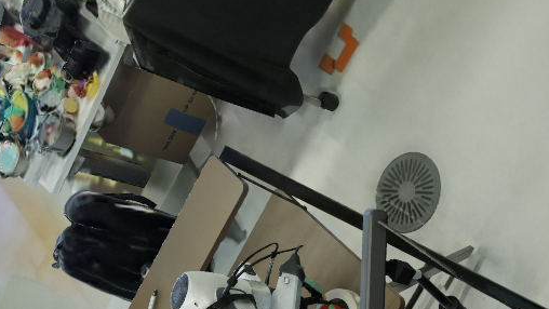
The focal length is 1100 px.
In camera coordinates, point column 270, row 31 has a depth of 10.0 ft.
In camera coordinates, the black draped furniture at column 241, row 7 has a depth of 9.7 ft.
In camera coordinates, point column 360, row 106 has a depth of 10.7 ft.
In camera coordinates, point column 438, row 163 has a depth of 9.8 ft.
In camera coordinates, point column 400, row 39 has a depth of 10.5 ft.
